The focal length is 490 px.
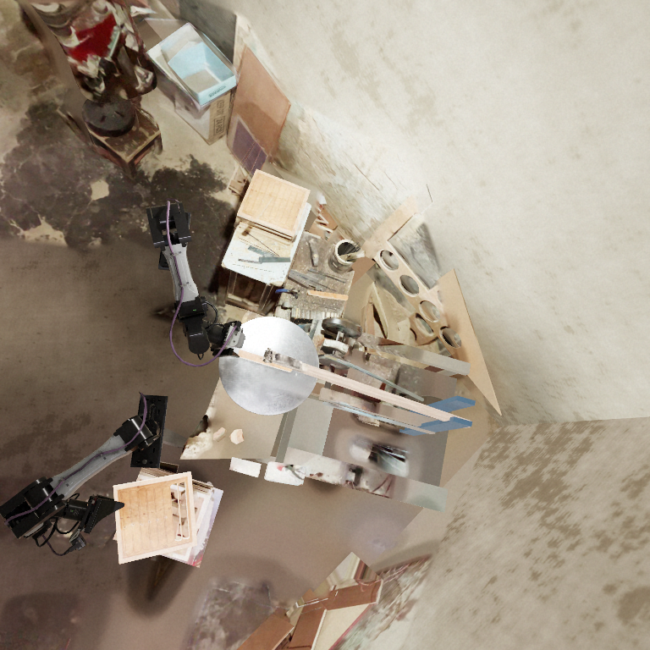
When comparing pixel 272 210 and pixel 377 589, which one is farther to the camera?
pixel 377 589

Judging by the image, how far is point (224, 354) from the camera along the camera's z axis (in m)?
1.448

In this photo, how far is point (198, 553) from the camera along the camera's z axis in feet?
5.677

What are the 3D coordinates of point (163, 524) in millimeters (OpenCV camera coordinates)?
(-514, 635, 1571)

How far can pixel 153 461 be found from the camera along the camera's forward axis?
143.0 cm

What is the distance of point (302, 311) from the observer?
2.024 metres

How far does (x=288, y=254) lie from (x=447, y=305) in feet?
2.488

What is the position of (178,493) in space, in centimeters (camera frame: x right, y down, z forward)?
(-47.6, 54.5, 160.0)

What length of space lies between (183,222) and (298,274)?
0.923 m

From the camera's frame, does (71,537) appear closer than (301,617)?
Yes

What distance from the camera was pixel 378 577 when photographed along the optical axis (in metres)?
2.176

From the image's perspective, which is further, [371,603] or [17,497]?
[371,603]

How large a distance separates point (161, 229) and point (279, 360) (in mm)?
472

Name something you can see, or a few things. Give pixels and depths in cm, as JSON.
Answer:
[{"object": "slotted board", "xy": [154, 520], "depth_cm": 156.2}, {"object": "wooden board", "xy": [283, 208], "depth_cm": 199.0}, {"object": "stool", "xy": [235, 249], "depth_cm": 204.8}]

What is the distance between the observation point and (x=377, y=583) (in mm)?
2152

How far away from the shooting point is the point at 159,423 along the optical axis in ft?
4.793

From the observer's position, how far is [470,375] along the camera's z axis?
242.1cm

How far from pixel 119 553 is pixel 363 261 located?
5.303 feet
